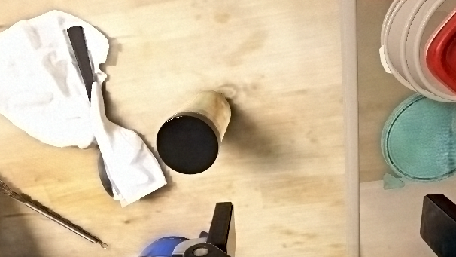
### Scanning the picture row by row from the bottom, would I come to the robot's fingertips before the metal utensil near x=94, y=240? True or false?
False.

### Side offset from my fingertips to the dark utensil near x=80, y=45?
That's 20.6 centimeters left.

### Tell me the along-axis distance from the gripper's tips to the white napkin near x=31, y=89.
It's 20.3 centimeters.

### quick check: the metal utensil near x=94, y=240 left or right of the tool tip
Pretty sure it's left.

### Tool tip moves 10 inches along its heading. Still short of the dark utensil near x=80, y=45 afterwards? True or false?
false

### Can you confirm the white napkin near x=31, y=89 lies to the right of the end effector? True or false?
false

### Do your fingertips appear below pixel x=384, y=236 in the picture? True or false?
False.

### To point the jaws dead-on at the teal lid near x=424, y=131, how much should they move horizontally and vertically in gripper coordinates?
Shift 14.0 centimeters right and 1.1 centimeters down.

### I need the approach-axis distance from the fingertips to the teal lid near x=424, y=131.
The teal lid near x=424, y=131: 19.6 centimeters.

